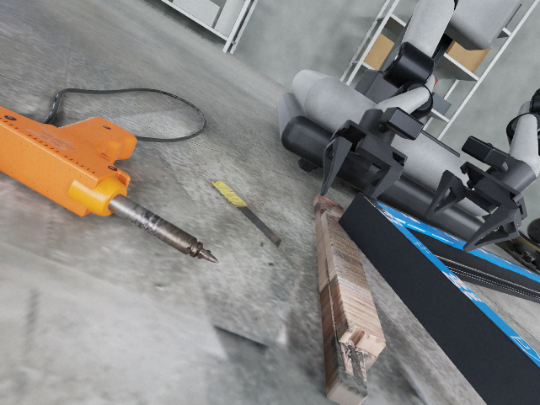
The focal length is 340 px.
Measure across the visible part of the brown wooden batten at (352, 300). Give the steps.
Real size ≈ 4.6 cm
Edges: (320, 303), (373, 299)
Size in pixels = √((373 − 320)² + (303 − 299)²) = 53 px
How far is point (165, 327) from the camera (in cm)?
19.7
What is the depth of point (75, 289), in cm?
18.7
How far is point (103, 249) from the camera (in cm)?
22.2
